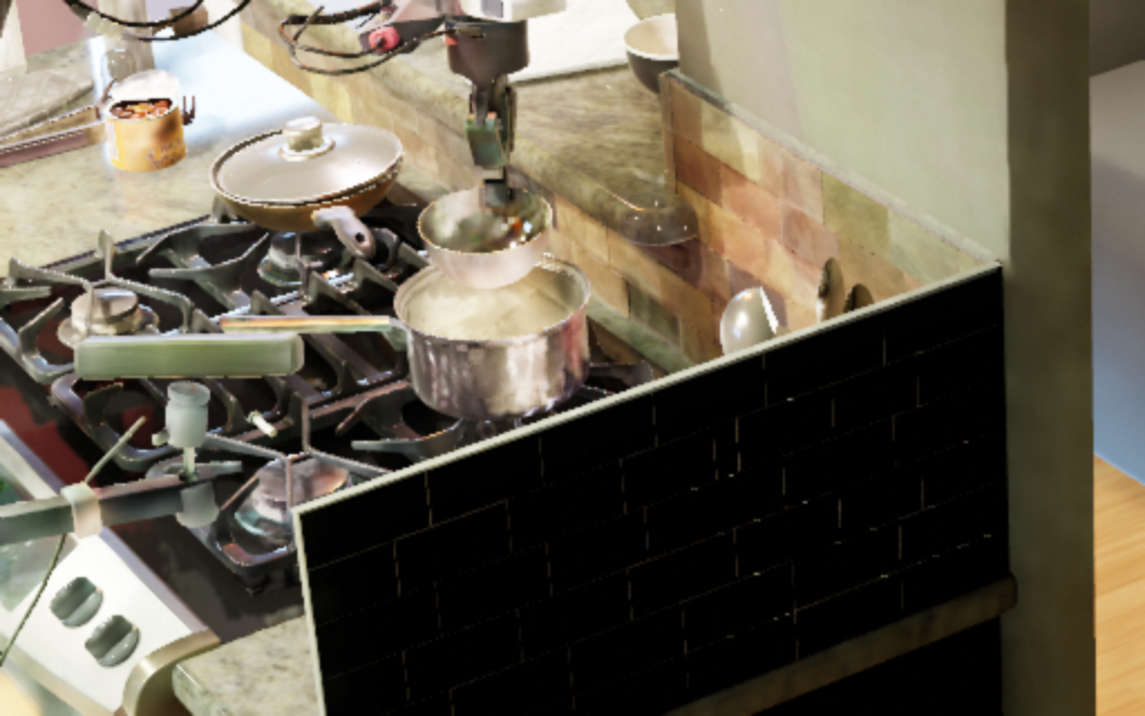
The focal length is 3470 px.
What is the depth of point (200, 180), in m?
3.800
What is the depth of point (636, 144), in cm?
337.3
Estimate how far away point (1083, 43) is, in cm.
262.9
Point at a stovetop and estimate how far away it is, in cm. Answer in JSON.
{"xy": [403, 439], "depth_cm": 318.5}
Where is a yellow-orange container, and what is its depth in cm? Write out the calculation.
Position in the image: (150, 99)
Edges: (105, 125), (180, 117)
Span in the image = √((180 - 105)² + (125 - 117)²) = 75 px
Physical span ≈ 8.3 cm
Depth = focal length × physical span / span in the image = 3470 × 8.3 / 75 = 384.0 cm
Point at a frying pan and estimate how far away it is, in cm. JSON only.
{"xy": [327, 211], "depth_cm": 347.5}
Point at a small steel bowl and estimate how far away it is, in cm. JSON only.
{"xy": [477, 240], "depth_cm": 317.5}
